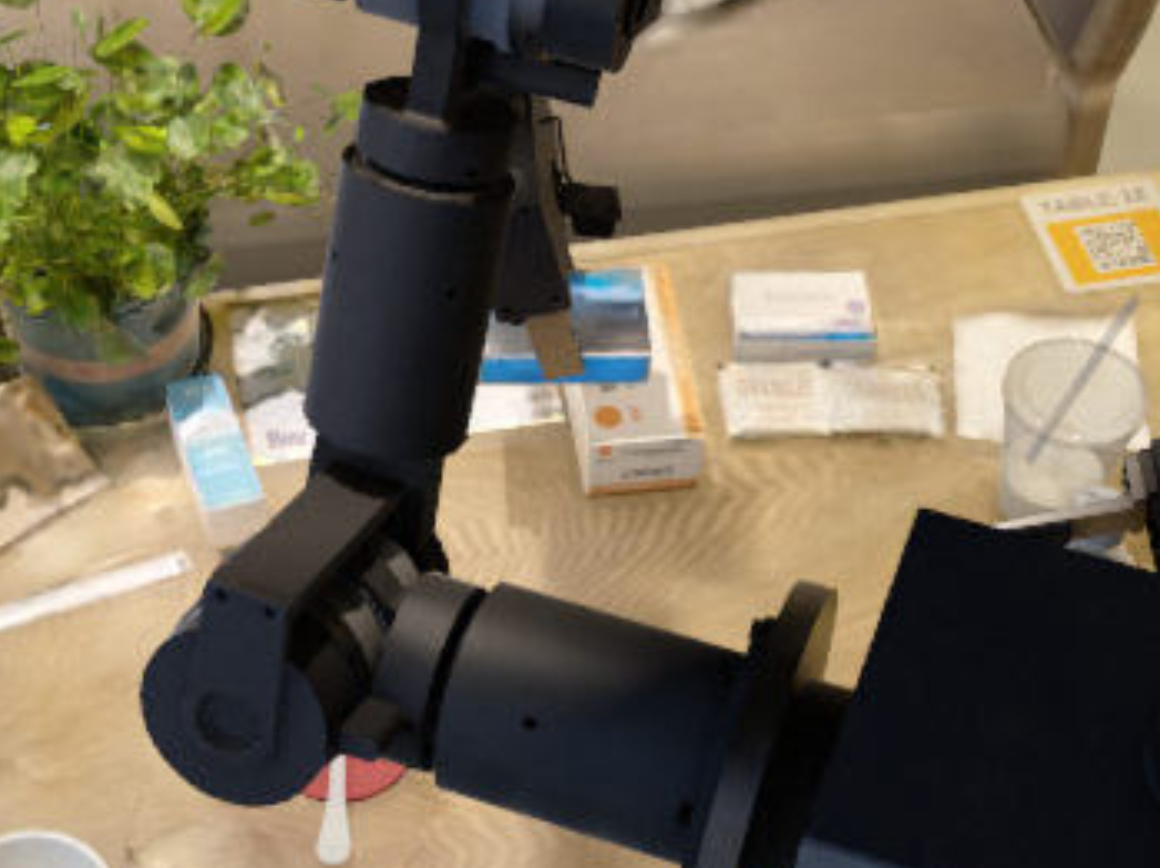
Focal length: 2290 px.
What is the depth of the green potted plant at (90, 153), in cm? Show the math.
True span ≈ 22.7 cm
Edges: (14, 361), (140, 17)
Span in the image = √((140 - 14)² + (361 - 17)²) = 366 px
Depth = focal length · true span / span in the image = 2290 · 22.7 / 366 = 142.0 cm
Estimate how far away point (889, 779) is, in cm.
84.8
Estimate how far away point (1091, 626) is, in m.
0.894
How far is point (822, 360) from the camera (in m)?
1.570
